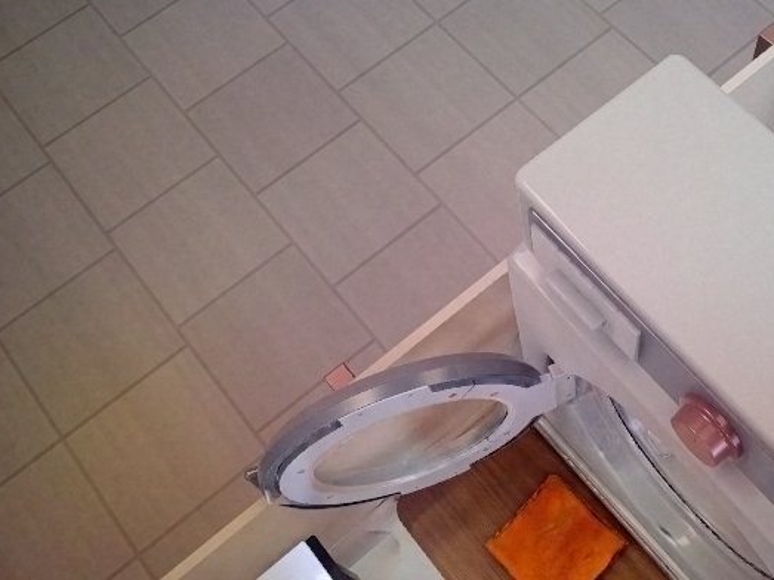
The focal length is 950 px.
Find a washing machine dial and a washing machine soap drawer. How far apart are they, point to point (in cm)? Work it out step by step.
Washing machine dial: at (706, 429), depth: about 55.2 cm
Washing machine soap drawer: at (585, 302), depth: about 60.6 cm
Offset across the image: about 9.8 cm
Depth offset = 60.6 - 55.2 = 5.4 cm
Distance = sqrt(offset across the image^2 + depth offset^2) = sqrt(9.8^2 + 5.4^2) = 11.2 cm
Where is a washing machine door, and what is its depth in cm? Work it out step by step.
Location: (395, 437)
Edge pixels: (247, 481), (551, 380)
Span in pixels = sqrt((551 - 247)^2 + (481 - 380)^2) = 320 px
Real span: about 25.8 cm
Distance = focal length * real span / span in pixels = 950 * 25.8 / 320 = 76.6 cm
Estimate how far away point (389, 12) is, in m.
2.360
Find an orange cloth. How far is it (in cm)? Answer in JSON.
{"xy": [569, 534], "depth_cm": 95.2}
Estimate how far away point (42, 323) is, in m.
2.053
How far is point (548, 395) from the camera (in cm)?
80.4
